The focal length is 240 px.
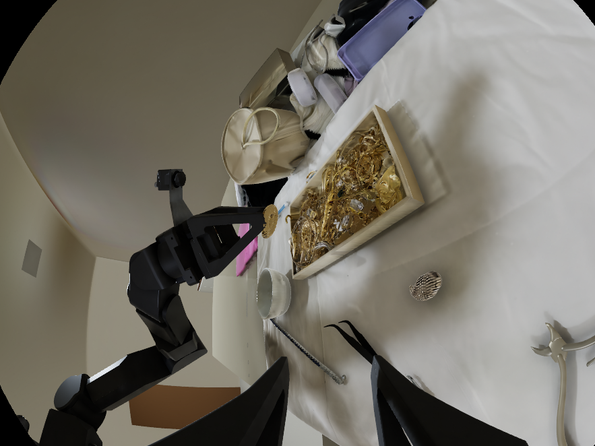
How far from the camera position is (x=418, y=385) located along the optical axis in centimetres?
13.6

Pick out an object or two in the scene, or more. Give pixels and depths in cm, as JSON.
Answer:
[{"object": "round beige bag", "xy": [268, 131], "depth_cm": 39.2}, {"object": "silver nippers", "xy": [553, 349], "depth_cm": 6.0}, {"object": "ribbed gold jewellery", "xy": [271, 223], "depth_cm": 27.2}, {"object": "white bowl", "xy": [280, 296], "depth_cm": 35.2}]

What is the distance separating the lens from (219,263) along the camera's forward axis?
0.238 meters

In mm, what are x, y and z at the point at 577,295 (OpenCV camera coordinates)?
(145, 35, 58)

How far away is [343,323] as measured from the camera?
0.241 metres

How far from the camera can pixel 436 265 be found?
155 millimetres

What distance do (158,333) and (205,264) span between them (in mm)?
246

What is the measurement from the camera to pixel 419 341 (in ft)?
0.499

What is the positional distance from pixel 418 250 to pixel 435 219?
0.028 meters

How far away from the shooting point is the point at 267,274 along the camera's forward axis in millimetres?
414

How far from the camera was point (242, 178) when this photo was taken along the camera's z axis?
451 millimetres

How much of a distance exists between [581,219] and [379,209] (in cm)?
16.8

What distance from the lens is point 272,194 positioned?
54.0 centimetres

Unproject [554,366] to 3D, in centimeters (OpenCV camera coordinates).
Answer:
(13.8, 7.6, 5.7)

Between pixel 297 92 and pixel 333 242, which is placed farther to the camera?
pixel 297 92

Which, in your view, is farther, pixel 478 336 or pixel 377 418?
pixel 478 336

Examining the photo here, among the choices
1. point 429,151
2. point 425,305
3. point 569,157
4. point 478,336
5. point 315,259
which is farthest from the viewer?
point 315,259

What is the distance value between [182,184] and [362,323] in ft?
0.830
